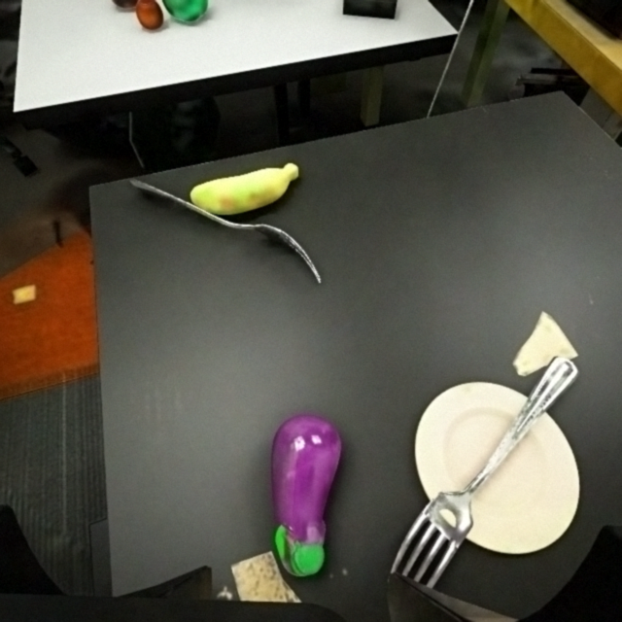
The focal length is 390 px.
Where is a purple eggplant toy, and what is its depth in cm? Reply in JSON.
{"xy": [303, 504], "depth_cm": 20.2}
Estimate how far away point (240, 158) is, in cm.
37.0
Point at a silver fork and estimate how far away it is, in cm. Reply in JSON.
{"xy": [554, 382], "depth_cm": 25.7}
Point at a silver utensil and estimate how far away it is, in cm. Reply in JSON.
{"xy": [274, 235], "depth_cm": 31.4}
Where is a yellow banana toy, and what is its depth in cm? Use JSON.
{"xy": [208, 198], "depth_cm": 31.7}
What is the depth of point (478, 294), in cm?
29.8
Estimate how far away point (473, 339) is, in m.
0.28
